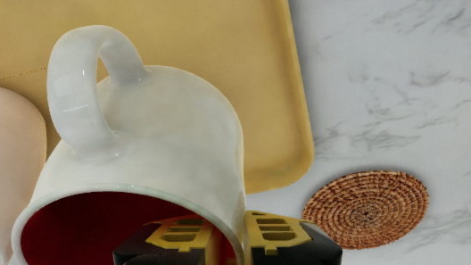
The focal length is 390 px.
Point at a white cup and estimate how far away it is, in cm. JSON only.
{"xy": [116, 139], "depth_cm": 13.0}
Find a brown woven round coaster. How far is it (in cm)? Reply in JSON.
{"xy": [395, 197], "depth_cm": 33.1}
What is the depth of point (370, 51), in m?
0.242
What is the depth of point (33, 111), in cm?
25.0
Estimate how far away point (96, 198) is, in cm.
19.7
